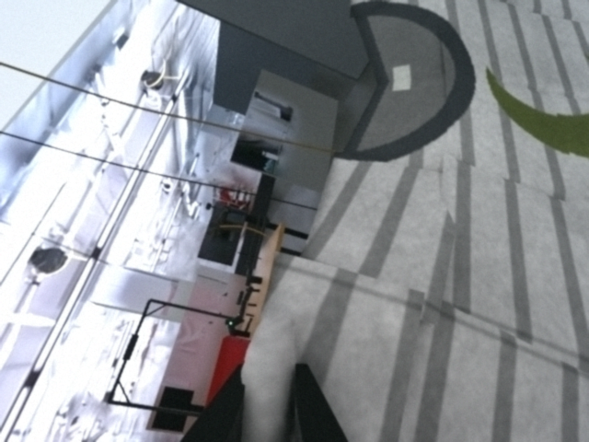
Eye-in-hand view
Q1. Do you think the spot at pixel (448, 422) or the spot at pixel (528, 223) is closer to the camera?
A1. spot at pixel (448, 422)

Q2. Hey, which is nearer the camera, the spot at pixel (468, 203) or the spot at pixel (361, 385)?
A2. spot at pixel (361, 385)

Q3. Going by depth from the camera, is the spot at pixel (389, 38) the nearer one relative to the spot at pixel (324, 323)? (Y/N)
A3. N.

